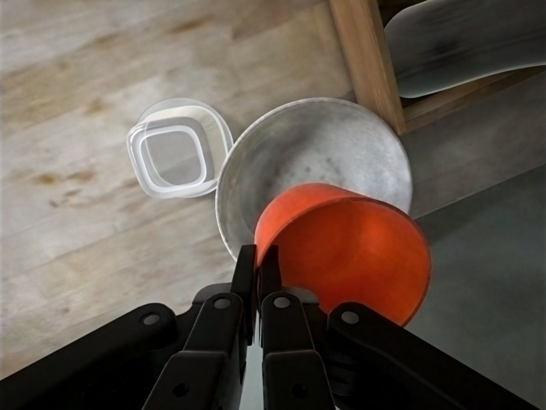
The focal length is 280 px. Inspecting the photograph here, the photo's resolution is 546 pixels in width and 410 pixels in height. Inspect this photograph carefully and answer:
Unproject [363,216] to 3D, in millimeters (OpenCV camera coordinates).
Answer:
(47, 6, 146)

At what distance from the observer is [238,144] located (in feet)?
0.593

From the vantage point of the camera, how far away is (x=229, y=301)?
82 mm

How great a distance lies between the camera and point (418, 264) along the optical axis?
0.391 ft

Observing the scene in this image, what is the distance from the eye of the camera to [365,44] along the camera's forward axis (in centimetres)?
18.3

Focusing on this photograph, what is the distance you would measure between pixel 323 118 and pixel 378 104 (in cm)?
3.9

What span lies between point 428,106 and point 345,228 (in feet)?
0.386

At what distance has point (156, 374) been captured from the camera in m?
0.075

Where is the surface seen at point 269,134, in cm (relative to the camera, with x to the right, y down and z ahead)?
(-0.3, -5.2, 21.0)

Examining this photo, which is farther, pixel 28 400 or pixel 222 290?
pixel 222 290

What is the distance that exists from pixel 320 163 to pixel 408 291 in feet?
0.441

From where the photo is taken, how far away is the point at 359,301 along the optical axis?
0.469 ft

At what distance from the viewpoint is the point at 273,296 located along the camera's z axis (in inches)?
3.27

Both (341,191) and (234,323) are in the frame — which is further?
(341,191)

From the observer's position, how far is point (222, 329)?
0.232 feet

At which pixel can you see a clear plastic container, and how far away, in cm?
(173,130), 16.4 cm

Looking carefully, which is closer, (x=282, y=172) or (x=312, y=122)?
(x=312, y=122)

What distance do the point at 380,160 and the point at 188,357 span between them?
7.91 inches
